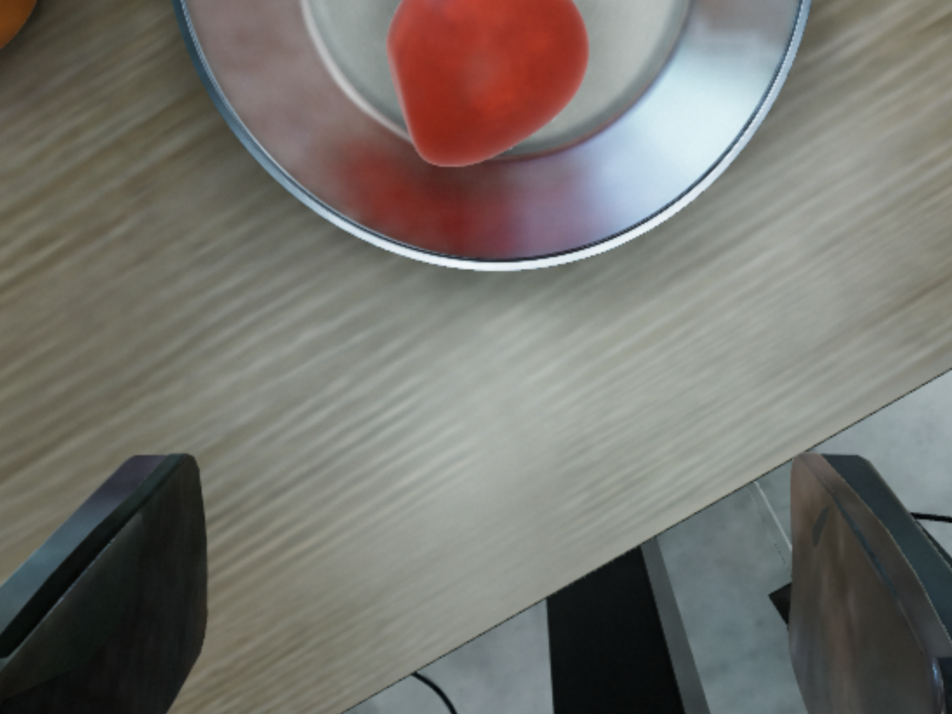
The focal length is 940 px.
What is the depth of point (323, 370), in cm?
24.3
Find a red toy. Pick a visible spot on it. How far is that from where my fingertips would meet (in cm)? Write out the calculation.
Where the fingertips would meet: pixel (501, 520), depth ≈ 10.3 cm
Red toy: pixel (478, 35), depth ≈ 18.3 cm
Forward = object depth - fingertip depth = 18.3 - 10.3 = 8.0 cm
Right of the fingertips ≈ -0.8 cm
Down from the fingertips ≈ -7.5 cm
Straight-line distance = √(forward² + right² + down²) = √(8.0² + (-0.8)² + (-7.5)²) = 11.0 cm
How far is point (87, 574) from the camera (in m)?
0.073
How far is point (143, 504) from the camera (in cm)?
8.3
